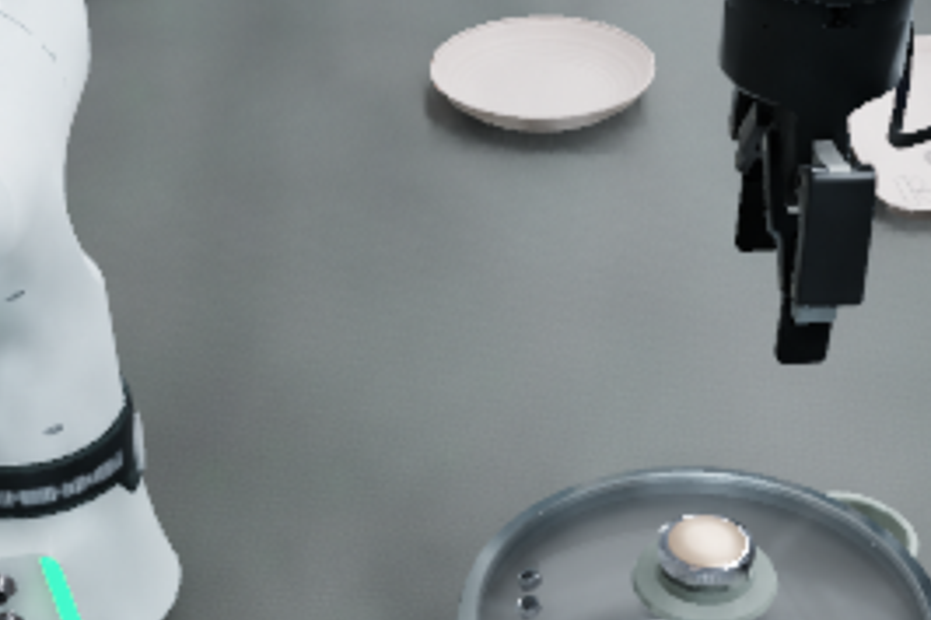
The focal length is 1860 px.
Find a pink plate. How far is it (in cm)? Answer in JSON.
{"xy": [495, 85], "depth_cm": 169.2}
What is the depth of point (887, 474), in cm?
125.2
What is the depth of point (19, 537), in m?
1.05
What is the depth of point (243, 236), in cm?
151.5
